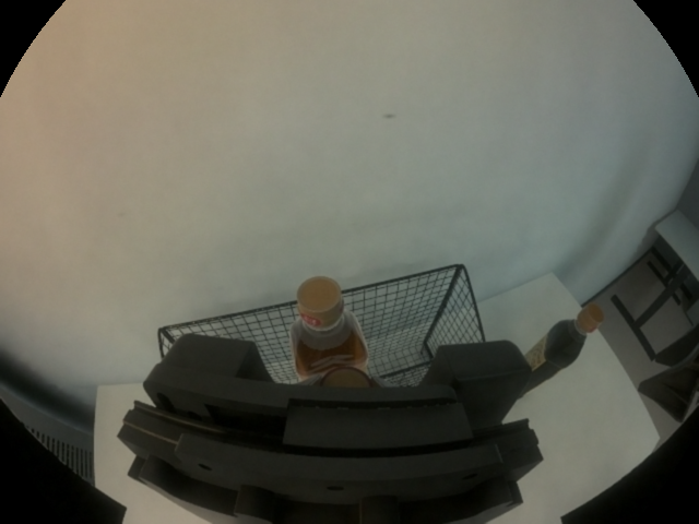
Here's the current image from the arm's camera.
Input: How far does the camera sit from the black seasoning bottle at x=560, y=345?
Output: Approximately 10.4 in
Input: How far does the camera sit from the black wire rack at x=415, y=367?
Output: Approximately 9.9 in
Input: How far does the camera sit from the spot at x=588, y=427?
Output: Approximately 11.9 in
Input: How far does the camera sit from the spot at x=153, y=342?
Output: Approximately 12.6 in
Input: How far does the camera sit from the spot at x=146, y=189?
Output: Approximately 7.2 in
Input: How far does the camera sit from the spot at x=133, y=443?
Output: Approximately 1.1 in
